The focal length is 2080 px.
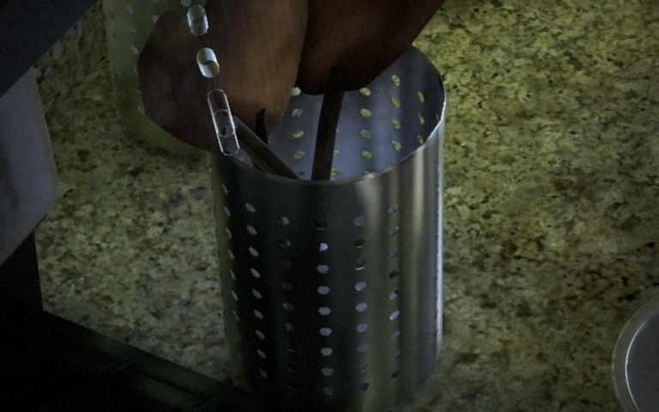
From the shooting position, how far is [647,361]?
109.2cm

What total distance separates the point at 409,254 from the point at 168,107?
15.8 cm

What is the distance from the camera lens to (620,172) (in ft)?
4.07

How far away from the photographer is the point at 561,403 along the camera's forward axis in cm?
111.0

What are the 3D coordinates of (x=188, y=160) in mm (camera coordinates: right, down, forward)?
(-85, -27, 1257)

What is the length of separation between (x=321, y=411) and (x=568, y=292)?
0.17 m

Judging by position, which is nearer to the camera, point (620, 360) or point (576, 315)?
point (620, 360)

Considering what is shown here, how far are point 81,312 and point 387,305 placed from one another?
20.7 cm

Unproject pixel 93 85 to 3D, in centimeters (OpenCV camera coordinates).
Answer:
(-14.9, -7.6, 131.1)

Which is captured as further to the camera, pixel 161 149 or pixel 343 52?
pixel 161 149

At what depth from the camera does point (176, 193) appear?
123.7 centimetres

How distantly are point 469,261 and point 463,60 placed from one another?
0.586 feet

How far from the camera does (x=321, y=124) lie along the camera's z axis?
41.95 inches

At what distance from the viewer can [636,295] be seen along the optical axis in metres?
1.17

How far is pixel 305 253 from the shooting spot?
1.01 m

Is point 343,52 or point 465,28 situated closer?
point 343,52

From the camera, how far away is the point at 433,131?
1.00m
